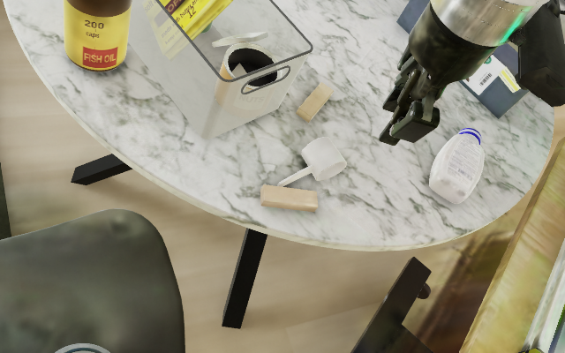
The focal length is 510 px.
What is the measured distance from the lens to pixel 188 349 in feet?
4.167

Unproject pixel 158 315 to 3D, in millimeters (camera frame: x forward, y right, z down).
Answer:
(818, -198, 222)

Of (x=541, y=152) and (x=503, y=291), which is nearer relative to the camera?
(x=503, y=291)

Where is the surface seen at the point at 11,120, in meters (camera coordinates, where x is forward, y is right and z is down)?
(1.437, -0.761, -0.157)

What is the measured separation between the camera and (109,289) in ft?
2.688

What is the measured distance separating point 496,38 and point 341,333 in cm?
113.9

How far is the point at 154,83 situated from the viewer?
2.352 ft

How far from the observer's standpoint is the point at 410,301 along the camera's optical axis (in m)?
1.436

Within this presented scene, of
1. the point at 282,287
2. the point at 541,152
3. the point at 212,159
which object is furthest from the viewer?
the point at 282,287

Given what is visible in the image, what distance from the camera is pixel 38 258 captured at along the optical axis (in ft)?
2.680

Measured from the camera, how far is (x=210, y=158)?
681 mm

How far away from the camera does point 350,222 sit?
70.1cm

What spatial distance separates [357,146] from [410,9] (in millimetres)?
338

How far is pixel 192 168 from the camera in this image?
66.4 centimetres

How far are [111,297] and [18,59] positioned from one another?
105.6cm

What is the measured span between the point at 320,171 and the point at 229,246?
81.6 cm
